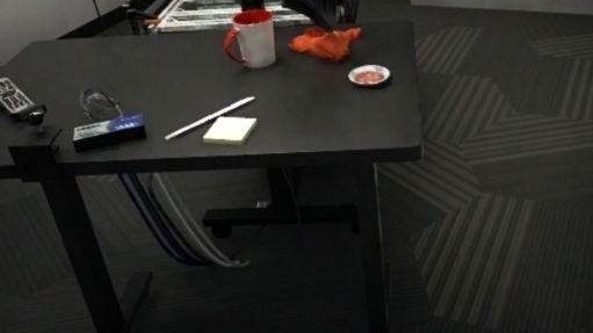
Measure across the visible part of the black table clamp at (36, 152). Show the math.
Actual span ≈ 14.4 cm
Opposite edges: (33, 104), (38, 182)
Apparent span = √((38 − 33)² + (182 − 104)²) = 78 px
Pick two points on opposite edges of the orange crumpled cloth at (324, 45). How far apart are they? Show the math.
Actual span ≈ 14.8 cm
Opposite edges: (287, 45), (349, 45)
Apparent span = 349 − 287 = 62 px
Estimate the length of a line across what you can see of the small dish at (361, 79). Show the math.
Actual span ≈ 8.3 cm
Opposite edges: (349, 75), (388, 75)
Apparent span = 388 − 349 = 39 px
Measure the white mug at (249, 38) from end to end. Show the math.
Actual span ≈ 13.2 cm
Opposite edges: (247, 10), (251, 67)
Apparent span = √((251 − 247)² + (67 − 10)²) = 57 px
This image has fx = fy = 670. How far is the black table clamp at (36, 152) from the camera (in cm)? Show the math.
Distance = focal length × actual span ÷ apparent span = 670 × 14.4 ÷ 78 = 123.7 cm
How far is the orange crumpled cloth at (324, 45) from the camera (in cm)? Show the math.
Distance = focal length × actual span ÷ apparent span = 670 × 14.8 ÷ 62 = 159.9 cm
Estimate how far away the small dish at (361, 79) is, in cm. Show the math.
Distance = focal length × actual span ÷ apparent span = 670 × 8.3 ÷ 39 = 142.6 cm
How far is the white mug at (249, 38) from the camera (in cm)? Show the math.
Distance = focal length × actual span ÷ apparent span = 670 × 13.2 ÷ 57 = 155.2 cm
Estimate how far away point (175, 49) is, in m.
1.65
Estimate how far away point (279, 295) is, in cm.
205.0
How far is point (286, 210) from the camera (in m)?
2.23
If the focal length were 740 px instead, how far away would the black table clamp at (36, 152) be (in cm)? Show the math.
Distance = focal length × actual span ÷ apparent span = 740 × 14.4 ÷ 78 = 136.6 cm
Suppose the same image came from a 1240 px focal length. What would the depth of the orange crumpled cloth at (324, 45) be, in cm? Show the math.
Distance = focal length × actual span ÷ apparent span = 1240 × 14.8 ÷ 62 = 296.0 cm
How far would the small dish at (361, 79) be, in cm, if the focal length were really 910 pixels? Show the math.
Distance = focal length × actual span ÷ apparent span = 910 × 8.3 ÷ 39 = 193.7 cm
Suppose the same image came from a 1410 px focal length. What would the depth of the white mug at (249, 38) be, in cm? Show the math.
Distance = focal length × actual span ÷ apparent span = 1410 × 13.2 ÷ 57 = 326.5 cm
